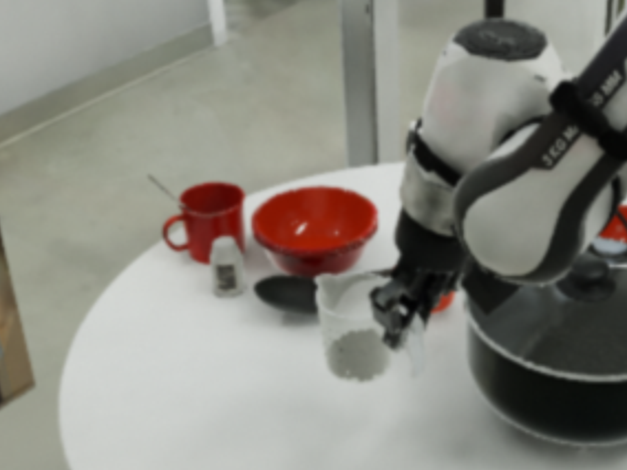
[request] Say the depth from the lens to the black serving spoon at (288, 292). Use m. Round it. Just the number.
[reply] 1.4
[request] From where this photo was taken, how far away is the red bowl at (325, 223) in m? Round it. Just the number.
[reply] 1.5
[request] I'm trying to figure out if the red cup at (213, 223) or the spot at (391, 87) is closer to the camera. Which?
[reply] red cup at (213, 223)
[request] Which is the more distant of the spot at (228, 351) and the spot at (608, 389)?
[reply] spot at (228, 351)
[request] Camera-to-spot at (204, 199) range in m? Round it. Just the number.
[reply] 1.5
